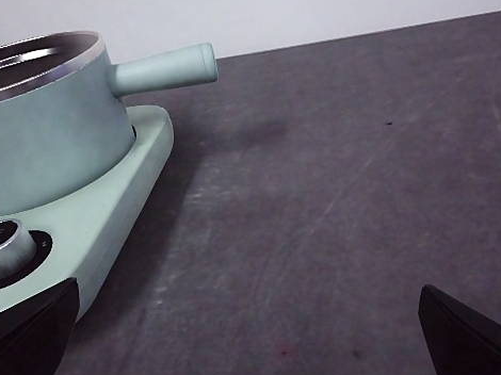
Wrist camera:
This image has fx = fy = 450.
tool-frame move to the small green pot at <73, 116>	left: 11.9 centimetres; up: 1.1 centimetres; forward: 19.8 centimetres
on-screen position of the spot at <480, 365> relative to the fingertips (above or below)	below
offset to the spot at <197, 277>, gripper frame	left: 3.1 centimetres; down: 9.2 centimetres; forward: 16.4 centimetres
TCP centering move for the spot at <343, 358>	right: 5.2 centimetres; down: 9.3 centimetres
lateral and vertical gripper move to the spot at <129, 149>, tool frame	left: 9.4 centimetres; down: 2.7 centimetres
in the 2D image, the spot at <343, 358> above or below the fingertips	below
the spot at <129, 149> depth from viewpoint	37.2 centimetres
